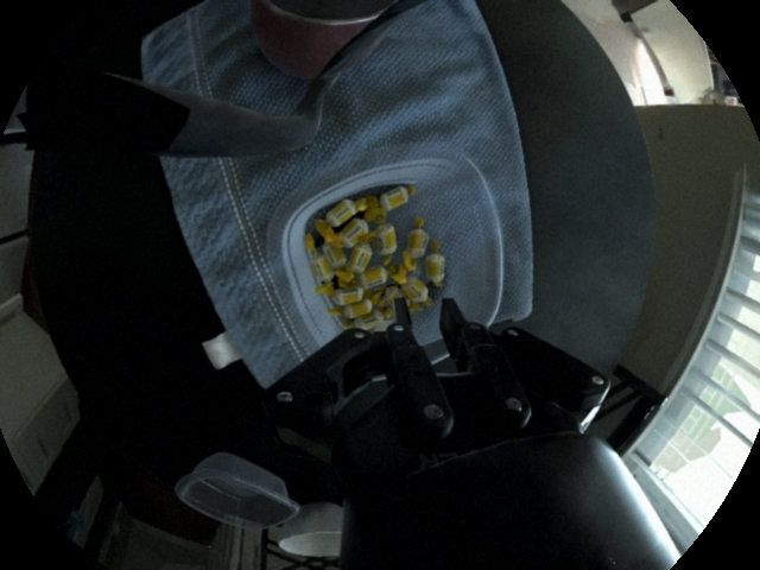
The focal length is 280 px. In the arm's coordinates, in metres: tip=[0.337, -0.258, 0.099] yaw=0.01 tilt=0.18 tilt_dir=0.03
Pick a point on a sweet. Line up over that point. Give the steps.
Sweet: pixel (416, 241)
Where the gripper would land: (391, 272)
Gap right in the image ~ 0.019 m
Gap up in the image ~ 0.029 m
Image right, in the arm's axes = (cos(yaw), sin(yaw)) = (cos(0.01), sin(0.01)) = (1.000, 0.010)
Image up, in the arm's axes = (-sin(yaw), cos(yaw)) = (-0.010, 1.000)
Move = gap right * image right + gap up * image up = 0.019 * (1.000, 0.010) + 0.029 * (-0.010, 1.000) = (0.019, 0.029) m
Target = tip + move = (0.337, -0.258) + (0.019, 0.029) = (0.356, -0.229) m
Distance to move = sqrt(0.019**2 + 0.029**2) = 0.035 m
Lined up before the move (within 0.02 m)? 0.035 >= 0.02, so no
